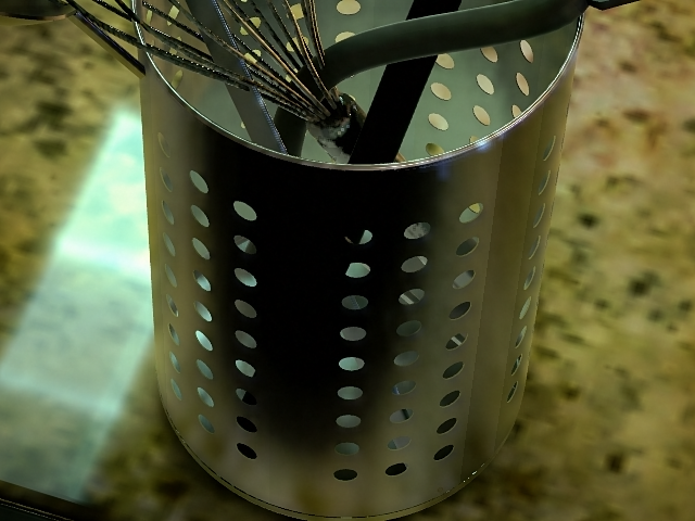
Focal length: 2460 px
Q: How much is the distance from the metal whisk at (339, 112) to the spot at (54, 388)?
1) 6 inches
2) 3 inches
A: 1
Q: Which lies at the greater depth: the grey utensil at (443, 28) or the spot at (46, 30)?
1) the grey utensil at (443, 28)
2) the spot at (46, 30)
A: 2
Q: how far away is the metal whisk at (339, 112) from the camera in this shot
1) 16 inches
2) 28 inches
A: 2
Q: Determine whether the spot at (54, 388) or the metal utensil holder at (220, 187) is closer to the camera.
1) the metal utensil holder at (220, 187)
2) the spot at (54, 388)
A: 1
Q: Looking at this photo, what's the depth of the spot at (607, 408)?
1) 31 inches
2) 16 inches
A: 1
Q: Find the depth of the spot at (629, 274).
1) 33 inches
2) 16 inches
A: 1
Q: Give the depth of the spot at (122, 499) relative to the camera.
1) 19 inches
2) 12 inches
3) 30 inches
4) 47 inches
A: 3
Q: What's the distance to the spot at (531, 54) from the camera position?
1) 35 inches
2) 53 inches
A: 1
